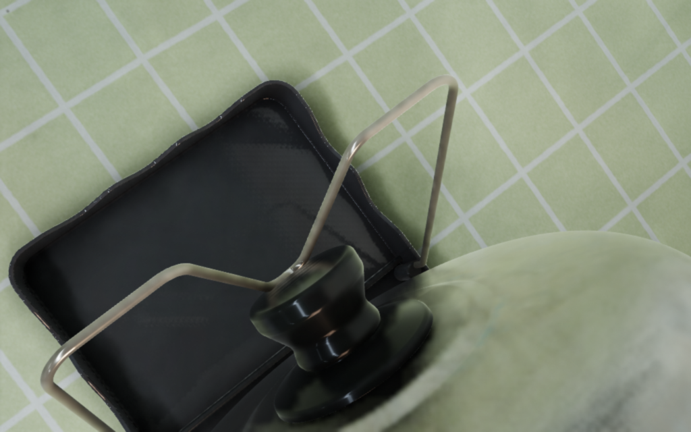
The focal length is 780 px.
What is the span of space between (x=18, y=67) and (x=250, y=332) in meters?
0.149

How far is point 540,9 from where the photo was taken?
39.2cm

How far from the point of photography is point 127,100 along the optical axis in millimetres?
338

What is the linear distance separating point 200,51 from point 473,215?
0.483 feet

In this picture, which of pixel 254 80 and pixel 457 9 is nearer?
pixel 254 80

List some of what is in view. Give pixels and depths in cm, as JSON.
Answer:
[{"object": "black lid rack", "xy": [200, 228], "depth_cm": 33.6}]

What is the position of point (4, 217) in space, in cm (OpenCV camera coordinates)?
(-14.0, 0.1, 32.0)

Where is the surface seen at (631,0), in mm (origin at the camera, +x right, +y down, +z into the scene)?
(149, -112, 406)

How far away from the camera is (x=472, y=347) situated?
0.200 metres

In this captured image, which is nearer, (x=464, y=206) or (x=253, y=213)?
(x=253, y=213)

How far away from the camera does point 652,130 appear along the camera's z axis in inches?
15.74

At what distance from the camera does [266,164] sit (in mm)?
346

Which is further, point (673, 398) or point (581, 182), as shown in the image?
point (581, 182)

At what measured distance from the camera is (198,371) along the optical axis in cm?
32.9

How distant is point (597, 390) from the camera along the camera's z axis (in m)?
0.166

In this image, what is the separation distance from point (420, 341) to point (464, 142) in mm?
178

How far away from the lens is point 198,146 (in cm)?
34.0
